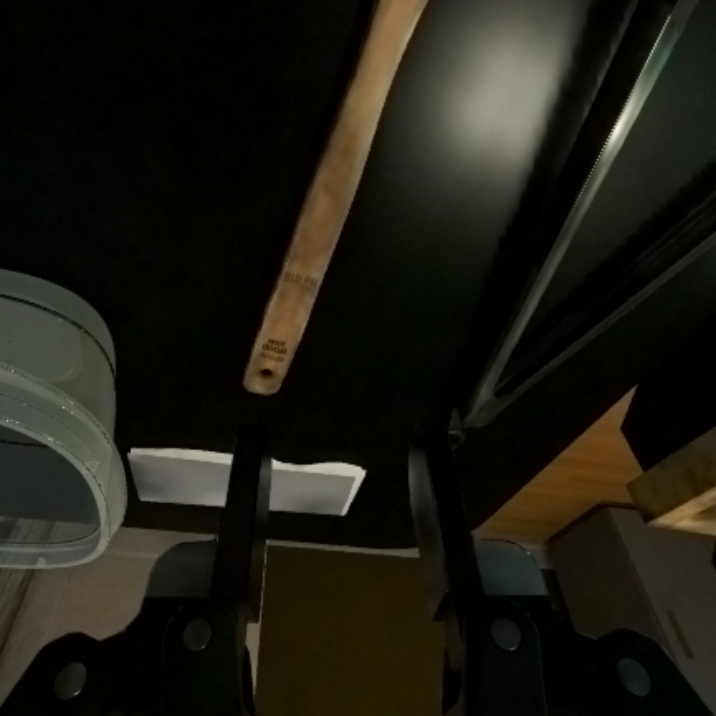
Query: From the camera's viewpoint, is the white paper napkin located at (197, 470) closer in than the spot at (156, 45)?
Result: no
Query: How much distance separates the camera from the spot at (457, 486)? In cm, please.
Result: 10.2 centimeters
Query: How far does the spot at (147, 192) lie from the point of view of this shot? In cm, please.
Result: 18.2 centimeters
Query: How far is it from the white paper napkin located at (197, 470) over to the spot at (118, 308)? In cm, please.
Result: 15.6 centimeters
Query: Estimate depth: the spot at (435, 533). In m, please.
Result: 0.097 meters
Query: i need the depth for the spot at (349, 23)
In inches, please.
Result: 5.7 inches
